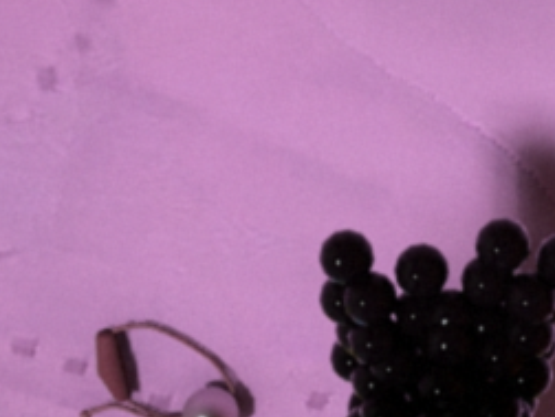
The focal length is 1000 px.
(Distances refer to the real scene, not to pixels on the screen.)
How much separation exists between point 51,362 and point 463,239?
79 mm

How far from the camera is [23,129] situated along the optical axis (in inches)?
6.56

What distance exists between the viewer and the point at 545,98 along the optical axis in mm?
151

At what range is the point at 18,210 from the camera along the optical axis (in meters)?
0.174

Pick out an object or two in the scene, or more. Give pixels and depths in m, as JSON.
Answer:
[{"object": "ball charm", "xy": [219, 415], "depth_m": 0.180}]

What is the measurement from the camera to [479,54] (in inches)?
5.87

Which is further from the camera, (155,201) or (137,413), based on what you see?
(137,413)

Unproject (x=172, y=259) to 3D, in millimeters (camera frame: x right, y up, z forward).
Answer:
(-17, -9, 175)

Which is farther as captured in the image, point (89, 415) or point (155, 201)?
point (89, 415)

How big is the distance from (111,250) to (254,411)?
0.135ft

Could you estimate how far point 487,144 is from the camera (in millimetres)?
156

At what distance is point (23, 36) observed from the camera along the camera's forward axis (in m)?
0.159

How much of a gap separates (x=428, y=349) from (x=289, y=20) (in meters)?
0.065

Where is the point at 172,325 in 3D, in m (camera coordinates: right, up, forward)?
(-0.018, -0.021, 0.182)

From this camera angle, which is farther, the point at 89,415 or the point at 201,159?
the point at 89,415

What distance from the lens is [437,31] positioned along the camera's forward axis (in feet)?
0.487

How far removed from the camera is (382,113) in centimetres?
15.6

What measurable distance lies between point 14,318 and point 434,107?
0.085m
